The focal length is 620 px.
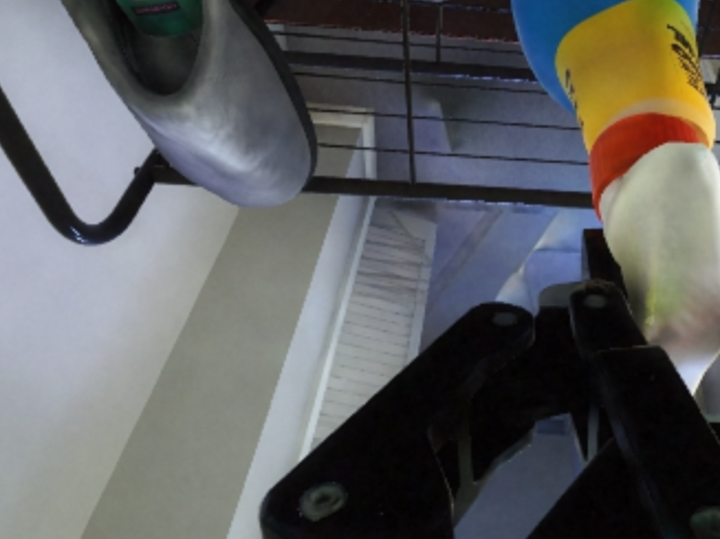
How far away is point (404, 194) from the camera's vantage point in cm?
48.4

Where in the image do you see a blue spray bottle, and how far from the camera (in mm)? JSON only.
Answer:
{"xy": [622, 40], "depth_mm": 176}

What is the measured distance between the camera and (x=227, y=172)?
0.411 metres

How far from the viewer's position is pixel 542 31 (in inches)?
8.10

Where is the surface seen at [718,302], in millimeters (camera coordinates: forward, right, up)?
(116, 75, -8)

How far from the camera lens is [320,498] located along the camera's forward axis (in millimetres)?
85

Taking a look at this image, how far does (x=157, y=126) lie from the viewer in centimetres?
36.7

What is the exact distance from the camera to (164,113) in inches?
13.93

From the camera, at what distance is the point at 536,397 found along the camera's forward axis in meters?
0.118

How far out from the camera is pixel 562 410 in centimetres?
11.8
